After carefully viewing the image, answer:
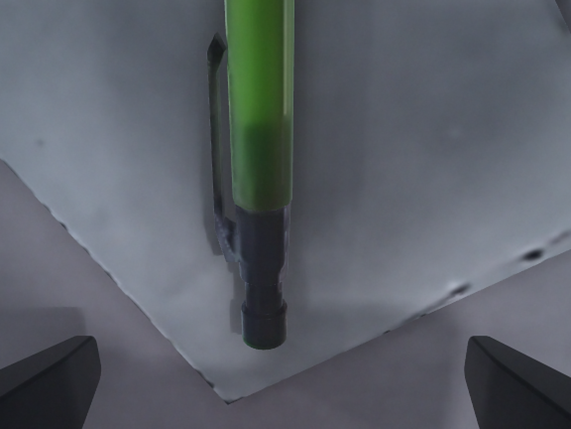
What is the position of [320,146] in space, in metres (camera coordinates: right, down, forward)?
(0.007, -0.014, 0.118)

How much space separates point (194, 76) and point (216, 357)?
0.07 meters

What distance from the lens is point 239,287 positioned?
134mm

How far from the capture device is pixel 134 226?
128mm

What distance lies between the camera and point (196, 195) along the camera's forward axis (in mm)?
124

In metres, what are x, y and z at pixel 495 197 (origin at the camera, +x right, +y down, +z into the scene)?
(0.046, -0.004, 0.122)

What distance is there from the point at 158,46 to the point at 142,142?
20 mm

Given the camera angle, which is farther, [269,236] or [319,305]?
[319,305]

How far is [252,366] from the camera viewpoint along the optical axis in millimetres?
144

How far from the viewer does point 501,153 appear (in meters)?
0.12

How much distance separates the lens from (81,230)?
0.13 meters

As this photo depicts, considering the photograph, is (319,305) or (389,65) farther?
(319,305)

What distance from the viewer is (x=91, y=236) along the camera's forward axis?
5.09 inches

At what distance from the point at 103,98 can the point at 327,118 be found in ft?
0.15

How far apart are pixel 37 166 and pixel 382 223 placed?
0.08 meters

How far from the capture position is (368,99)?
114 mm

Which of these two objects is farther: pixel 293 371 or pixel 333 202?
pixel 293 371
